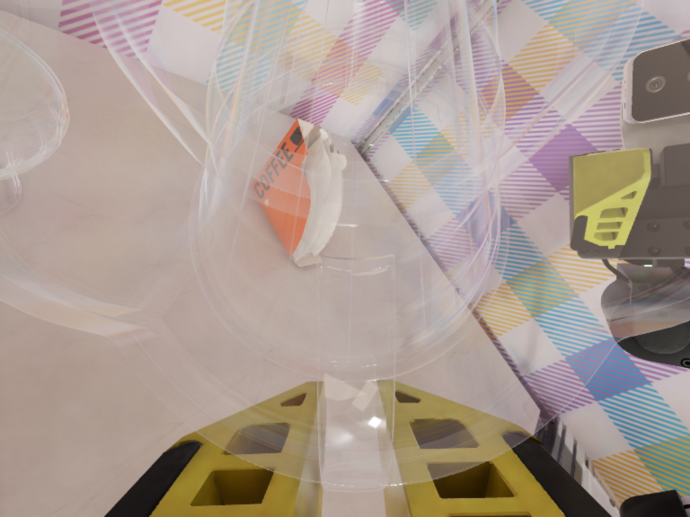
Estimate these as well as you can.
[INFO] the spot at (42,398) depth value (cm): 18.4
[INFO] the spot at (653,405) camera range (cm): 55.2
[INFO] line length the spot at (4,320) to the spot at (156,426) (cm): 10.9
